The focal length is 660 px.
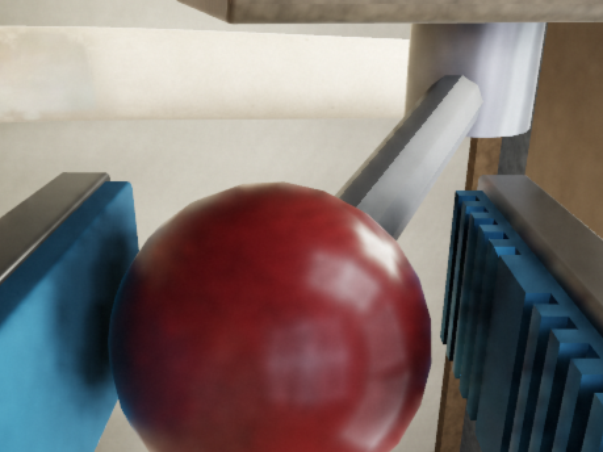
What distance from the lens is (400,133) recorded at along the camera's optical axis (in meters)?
0.10

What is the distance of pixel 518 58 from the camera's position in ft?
0.38

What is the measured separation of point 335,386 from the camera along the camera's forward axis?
0.168 feet

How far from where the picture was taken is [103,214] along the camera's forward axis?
0.225 ft

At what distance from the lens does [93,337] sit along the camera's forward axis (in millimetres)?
65

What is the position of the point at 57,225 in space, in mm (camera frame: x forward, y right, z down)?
(64, -24, 0)

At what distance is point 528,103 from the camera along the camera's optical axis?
12.0 cm

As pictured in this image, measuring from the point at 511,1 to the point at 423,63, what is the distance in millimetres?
30

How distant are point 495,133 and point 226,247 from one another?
0.08m

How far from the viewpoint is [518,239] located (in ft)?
0.21

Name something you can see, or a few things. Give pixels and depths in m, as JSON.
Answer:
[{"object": "red ball lever", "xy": [305, 401], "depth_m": 0.051}]

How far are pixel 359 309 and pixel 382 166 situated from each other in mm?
38

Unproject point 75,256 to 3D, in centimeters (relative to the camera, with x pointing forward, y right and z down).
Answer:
(6.0, -2.1, 0.3)

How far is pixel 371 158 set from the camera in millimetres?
92
